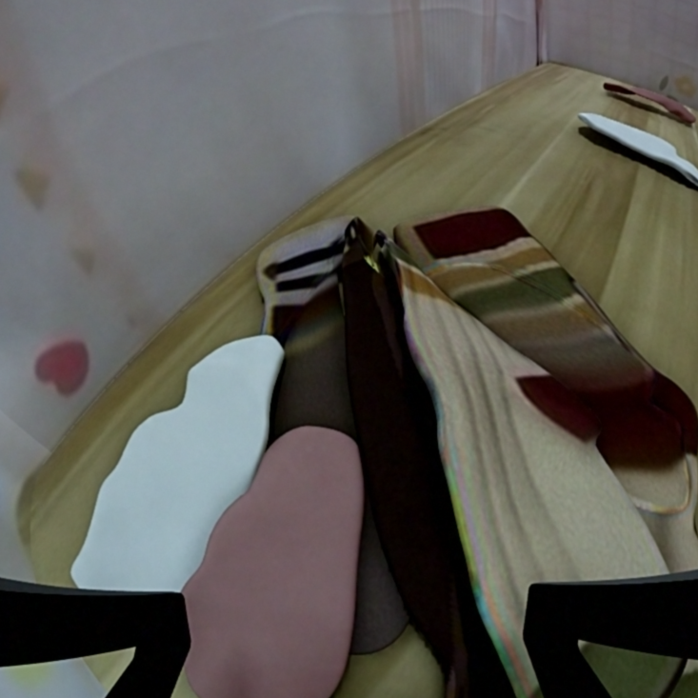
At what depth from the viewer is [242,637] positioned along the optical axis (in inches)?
4.06

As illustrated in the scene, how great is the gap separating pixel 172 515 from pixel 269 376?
0.07m

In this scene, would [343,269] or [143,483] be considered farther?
[343,269]

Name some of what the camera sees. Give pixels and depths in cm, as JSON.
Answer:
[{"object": "beige ribbed crew sock", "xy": [542, 445], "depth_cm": 12.7}, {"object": "white ankle sock", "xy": [661, 154], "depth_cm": 27.2}, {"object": "pink ankle sock", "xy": [251, 667], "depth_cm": 9.8}]

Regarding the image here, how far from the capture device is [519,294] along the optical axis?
0.629 feet

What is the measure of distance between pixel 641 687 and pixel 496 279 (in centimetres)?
19.7

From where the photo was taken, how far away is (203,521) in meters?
0.14

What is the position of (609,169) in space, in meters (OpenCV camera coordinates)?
(0.234, -0.170, 0.284)

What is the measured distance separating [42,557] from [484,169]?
15.97 inches

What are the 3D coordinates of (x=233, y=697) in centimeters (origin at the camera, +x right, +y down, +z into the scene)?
(-4.1, 11.5, 9.2)

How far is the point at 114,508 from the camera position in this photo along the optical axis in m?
0.14

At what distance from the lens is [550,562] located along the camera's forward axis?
101 mm

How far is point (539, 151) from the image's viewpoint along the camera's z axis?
12.17 inches

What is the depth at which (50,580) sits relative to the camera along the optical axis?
5.50 inches

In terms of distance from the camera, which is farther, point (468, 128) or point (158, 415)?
point (468, 128)

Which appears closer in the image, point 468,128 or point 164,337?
point 164,337

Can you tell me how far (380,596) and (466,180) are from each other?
0.938ft

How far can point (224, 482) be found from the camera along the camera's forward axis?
0.15 meters
